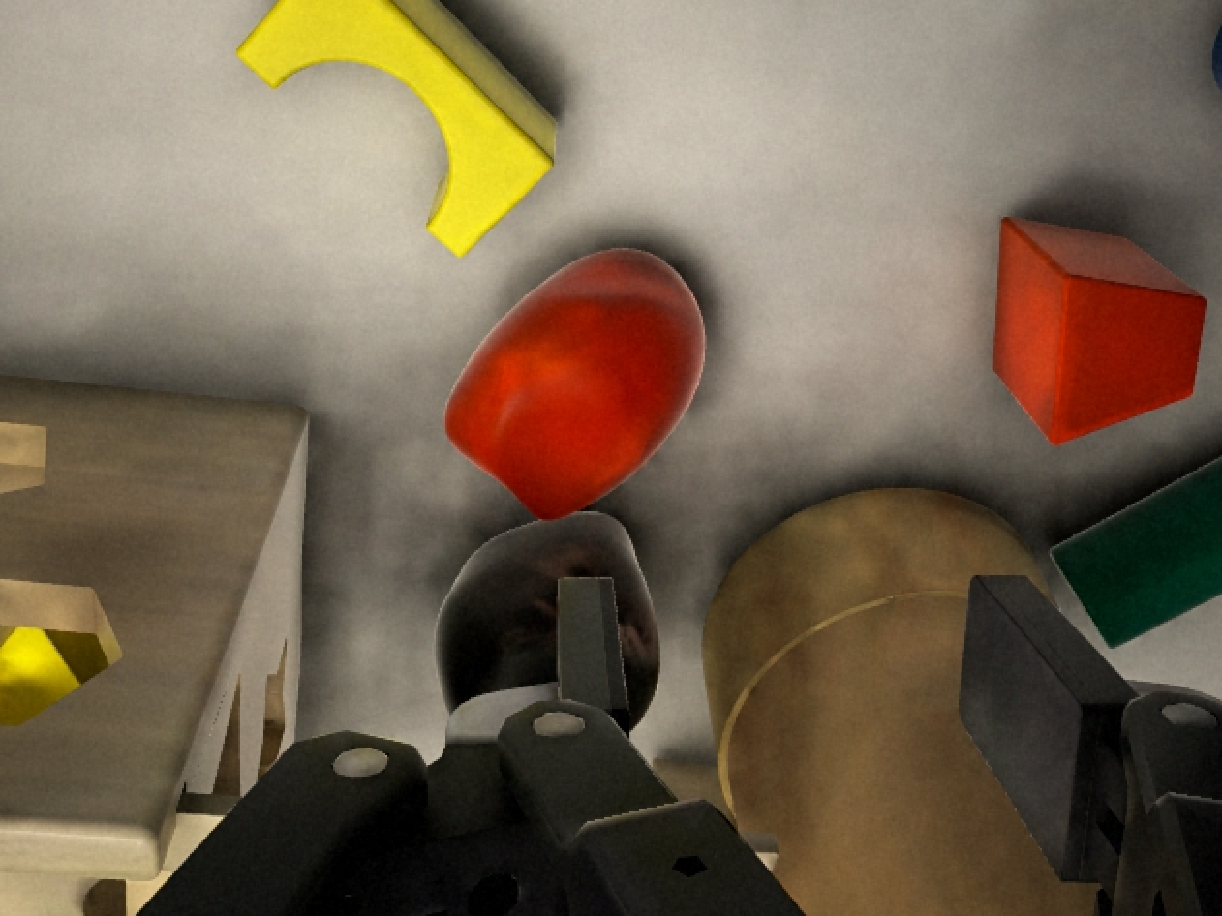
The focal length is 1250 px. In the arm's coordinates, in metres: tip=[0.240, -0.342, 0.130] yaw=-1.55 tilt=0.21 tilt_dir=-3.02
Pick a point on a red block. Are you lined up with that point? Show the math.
Red block: at (1056, 355)
Going straight down, the gripper lands at: (670, 257)
Error right in the image ≈ 0.081 m
Error up in the image ≈ -0.009 m
Image right, in the arm's axes = (cos(yaw), sin(yaw)) = (cos(-1.55), sin(-1.55)) = (0.021, -1.000)
Image up, in the arm's axes = (-sin(yaw), cos(yaw)) = (1.000, 0.021)
Move = error right × image right + error up × image up = 0.081 × (0.021, -1.000) + (-0.009) × (1.000, 0.021) = (-0.007, -0.081) m
Target = tip + move = (0.240, -0.342) + (-0.007, -0.081) = (0.233, -0.423) m
Length of the move = √((-0.007)² + (-0.081)²) = 0.081 m
Lined up (within 0.02 m)? 0.081 ≥ 0.02, so no
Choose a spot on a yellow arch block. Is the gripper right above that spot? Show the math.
Yellow arch block: at (469, 109)
Going straight down, the gripper lands at: (670, 257)
Error right in the image ≈ -0.044 m
Error up in the image ≈ 0.044 m
Image right, in the arm's axes = (cos(yaw), sin(yaw)) = (cos(-1.55), sin(-1.55)) = (0.021, -1.000)
Image up, in the arm's axes = (-sin(yaw), cos(yaw)) = (1.000, 0.021)
Move = error right × image right + error up × image up = -0.044 × (0.021, -1.000) + 0.044 × (1.000, 0.021) = (0.043, 0.045) m
Target = tip + move = (0.240, -0.342) + (0.043, 0.045) = (0.283, -0.297) m
Length of the move = √(0.043² + 0.045²) = 0.062 m
Lined up (within 0.02 m)? 0.062 ≥ 0.02, so no
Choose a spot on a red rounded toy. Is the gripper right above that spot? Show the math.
Red rounded toy: at (618, 378)
Going straight down, the gripper lands at: (670, 257)
Error right in the image ≈ -0.015 m
Error up in the image ≈ -0.011 m
Image right, in the arm's axes = (cos(yaw), sin(yaw)) = (cos(-1.55), sin(-1.55)) = (0.021, -1.000)
Image up, in the arm's axes = (-sin(yaw), cos(yaw)) = (1.000, 0.021)
Move = error right × image right + error up × image up = -0.015 × (0.021, -1.000) + (-0.011) × (1.000, 0.021) = (-0.011, 0.015) m
Target = tip + move = (0.240, -0.342) + (-0.011, 0.015) = (0.229, -0.327) m
Length of the move = √((-0.011)² + 0.015²) = 0.019 m
Lined up (within 0.02 m)? 0.019 < 0.02, so yes
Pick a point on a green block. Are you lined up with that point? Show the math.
Green block: at (1162, 576)
Going straight down, the gripper lands at: (670, 257)
Error right in the image ≈ 0.124 m
Error up in the image ≈ -0.076 m
Image right, in the arm's axes = (cos(yaw), sin(yaw)) = (cos(-1.55), sin(-1.55)) = (0.021, -1.000)
Image up, in the arm's axes = (-sin(yaw), cos(yaw)) = (1.000, 0.021)
Move = error right × image right + error up × image up = 0.124 × (0.021, -1.000) + (-0.076) × (1.000, 0.021) = (-0.073, -0.126) m
Target = tip + move = (0.240, -0.342) + (-0.073, -0.126) = (0.167, -0.468) m
Length of the move = √((-0.073)² + (-0.126)²) = 0.146 m
Lined up (within 0.02 m)? 0.146 ≥ 0.02, so no
